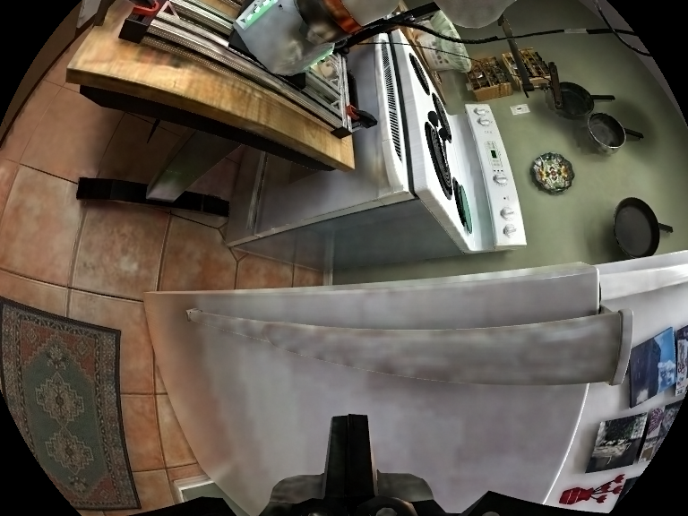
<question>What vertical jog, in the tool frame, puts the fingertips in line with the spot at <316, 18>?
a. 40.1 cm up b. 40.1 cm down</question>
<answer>a</answer>
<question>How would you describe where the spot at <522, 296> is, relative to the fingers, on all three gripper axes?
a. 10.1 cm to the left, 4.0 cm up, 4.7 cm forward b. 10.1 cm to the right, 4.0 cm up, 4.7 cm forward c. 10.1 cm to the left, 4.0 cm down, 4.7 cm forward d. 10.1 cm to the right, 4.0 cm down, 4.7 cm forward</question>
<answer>b</answer>
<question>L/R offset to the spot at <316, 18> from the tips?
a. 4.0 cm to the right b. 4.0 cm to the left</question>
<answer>b</answer>
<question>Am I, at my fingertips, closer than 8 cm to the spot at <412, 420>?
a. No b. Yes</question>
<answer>a</answer>
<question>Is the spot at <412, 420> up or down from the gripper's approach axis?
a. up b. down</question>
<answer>b</answer>
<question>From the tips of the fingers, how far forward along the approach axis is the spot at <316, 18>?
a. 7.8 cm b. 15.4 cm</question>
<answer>b</answer>
